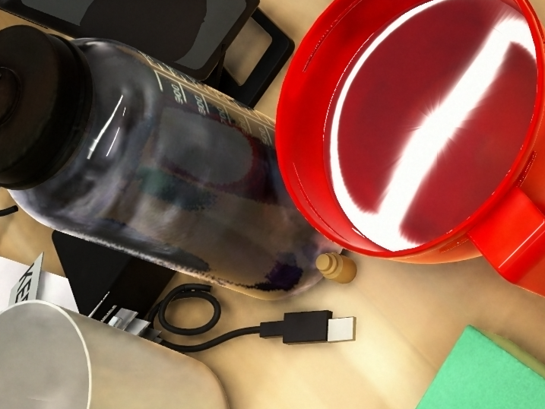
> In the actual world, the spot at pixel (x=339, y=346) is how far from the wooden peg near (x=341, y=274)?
1.4 inches
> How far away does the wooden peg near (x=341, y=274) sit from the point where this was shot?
25.3 inches
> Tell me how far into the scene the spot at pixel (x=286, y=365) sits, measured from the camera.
26.1 inches
